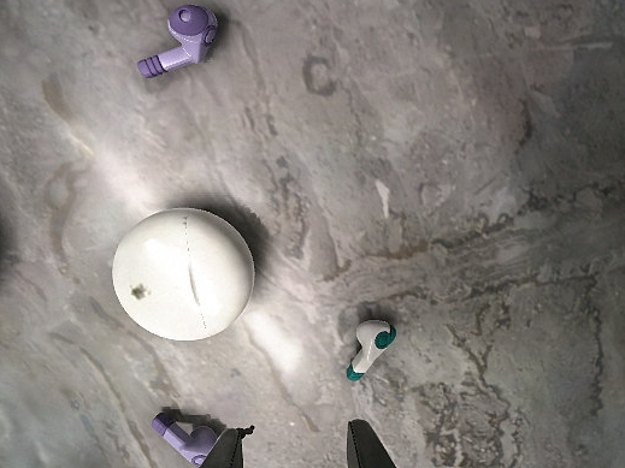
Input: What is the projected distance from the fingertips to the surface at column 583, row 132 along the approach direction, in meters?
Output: 0.061 meters
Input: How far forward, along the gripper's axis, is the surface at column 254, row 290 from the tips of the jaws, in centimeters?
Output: 5.8 centimeters
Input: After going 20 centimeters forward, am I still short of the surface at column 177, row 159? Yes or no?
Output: no
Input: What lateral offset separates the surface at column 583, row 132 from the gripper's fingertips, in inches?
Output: 4.4 inches right
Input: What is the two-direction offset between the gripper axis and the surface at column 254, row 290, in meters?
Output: 0.018 meters left / 0.013 meters up
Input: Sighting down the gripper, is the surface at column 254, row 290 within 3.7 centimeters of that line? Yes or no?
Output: yes
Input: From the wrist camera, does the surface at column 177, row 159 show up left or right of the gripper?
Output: left
